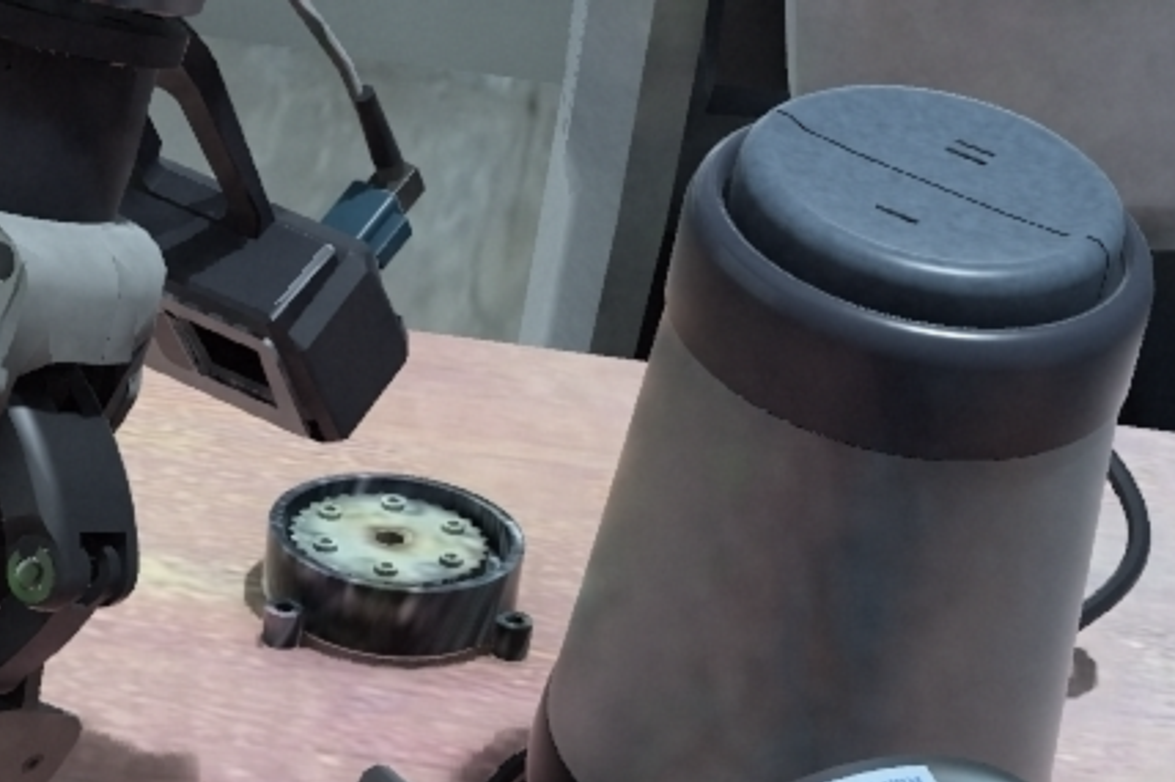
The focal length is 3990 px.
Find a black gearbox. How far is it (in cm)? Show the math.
Pixel: (429, 569)
Edge pixels: (263, 562), (521, 568)
Size in pixels = √((521 - 263)² + (568 - 562)²) = 258 px
True size ≈ 5.5 cm
Distance from the camera = focal length × true size / size in pixels = 3990 × 5.5 / 258 = 85.1 cm
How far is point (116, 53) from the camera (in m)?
0.600
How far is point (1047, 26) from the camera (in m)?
0.978
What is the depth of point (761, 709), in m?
0.727
